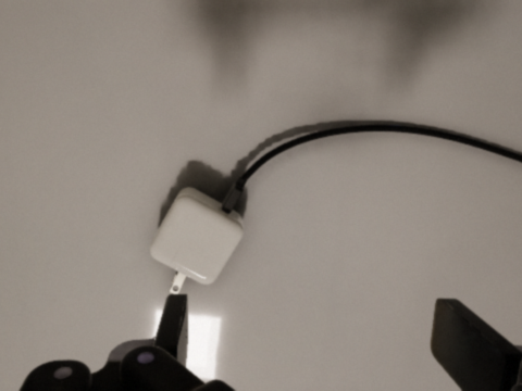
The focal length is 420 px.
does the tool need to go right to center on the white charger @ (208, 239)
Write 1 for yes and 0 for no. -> 0
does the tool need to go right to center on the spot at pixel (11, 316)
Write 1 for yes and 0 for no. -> 0
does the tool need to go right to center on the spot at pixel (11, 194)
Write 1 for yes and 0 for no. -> 0
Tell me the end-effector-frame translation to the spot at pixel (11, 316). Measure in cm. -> 17.5 cm to the left, 6.7 cm down, 11.5 cm forward
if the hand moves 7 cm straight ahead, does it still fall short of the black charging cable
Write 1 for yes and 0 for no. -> 1
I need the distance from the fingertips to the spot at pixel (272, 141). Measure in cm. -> 12.3 cm
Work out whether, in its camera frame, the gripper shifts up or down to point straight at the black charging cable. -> up
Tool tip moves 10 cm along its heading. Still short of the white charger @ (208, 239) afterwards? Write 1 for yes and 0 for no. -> 0
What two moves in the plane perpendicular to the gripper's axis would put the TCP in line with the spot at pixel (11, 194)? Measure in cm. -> 16.5 cm to the left, 1.9 cm up
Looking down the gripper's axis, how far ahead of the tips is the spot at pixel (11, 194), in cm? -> 11.3 cm
